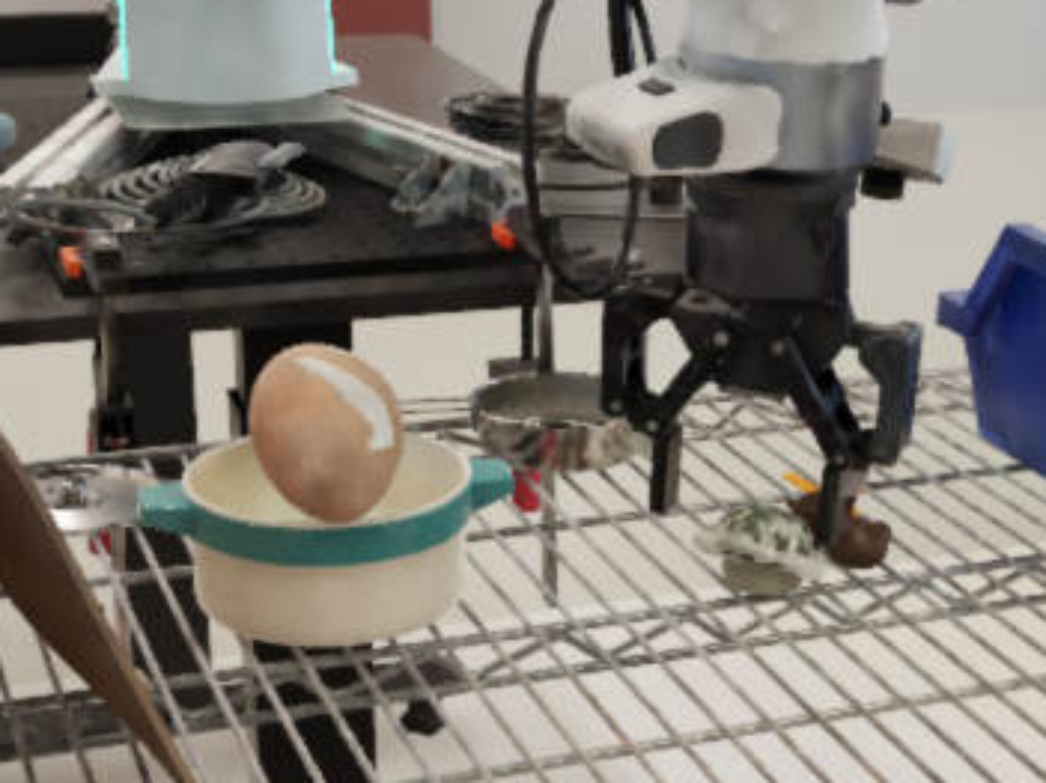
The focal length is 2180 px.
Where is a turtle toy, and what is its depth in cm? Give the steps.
Pixel: (767, 567)
Edge pixels: (724, 573), (810, 527)
Apparent span = sqrt((810 - 724)^2 + (573 - 527)^2) = 98 px
Physical span: about 4.5 cm
Depth = focal length * physical span / apparent span = 2180 * 4.5 / 98 = 100.1 cm
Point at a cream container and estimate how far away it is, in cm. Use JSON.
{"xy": [284, 579], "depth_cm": 90.7}
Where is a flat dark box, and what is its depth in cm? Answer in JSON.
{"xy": [13, 7], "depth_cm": 203.2}
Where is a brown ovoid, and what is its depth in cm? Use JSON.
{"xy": [338, 412], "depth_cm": 89.4}
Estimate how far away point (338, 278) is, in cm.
134.3
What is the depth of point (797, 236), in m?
0.923
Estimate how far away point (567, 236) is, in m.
1.460
